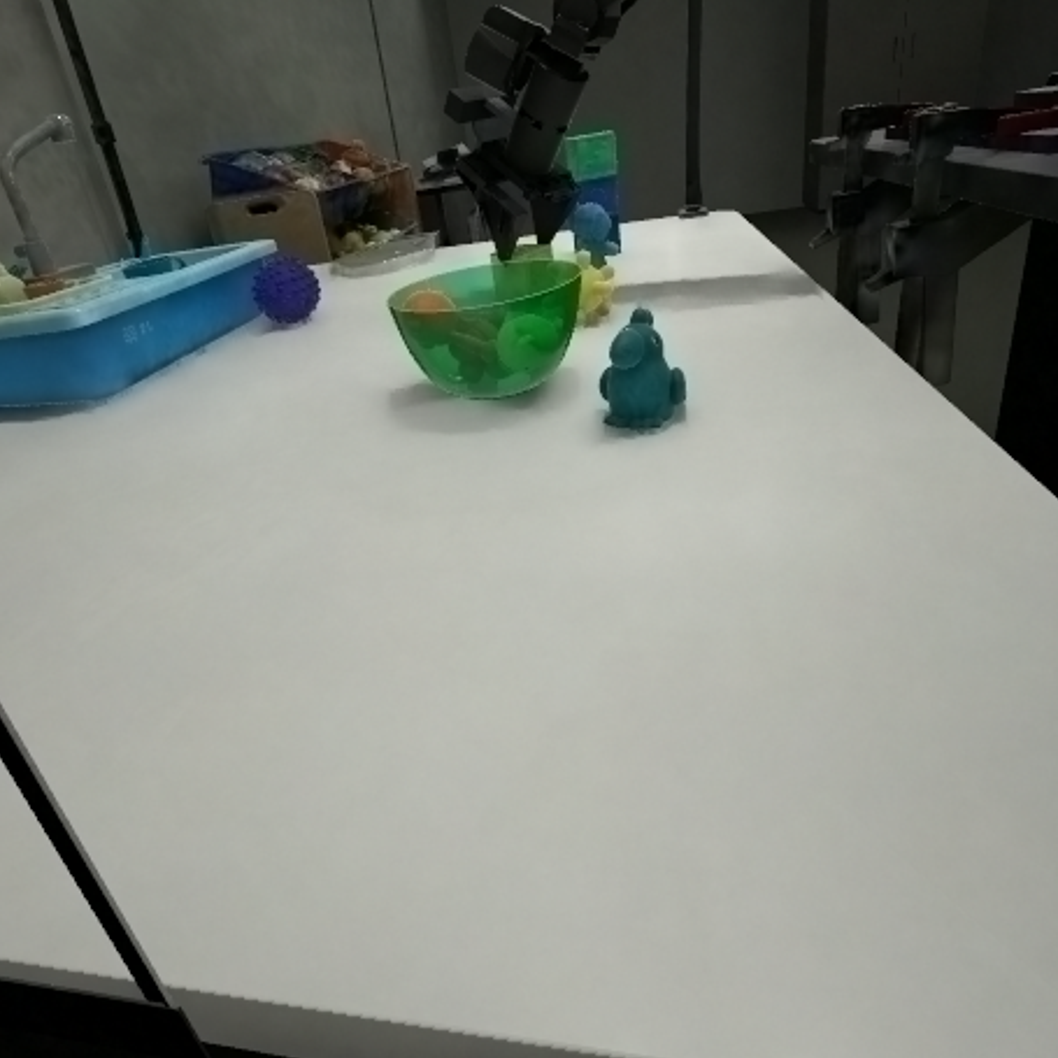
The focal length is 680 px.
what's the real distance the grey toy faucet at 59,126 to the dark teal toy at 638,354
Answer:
The actual distance between the grey toy faucet at 59,126 and the dark teal toy at 638,354 is close to 84.8cm.
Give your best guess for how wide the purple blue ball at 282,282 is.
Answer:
In reality, the purple blue ball at 282,282 is 8.5cm wide.
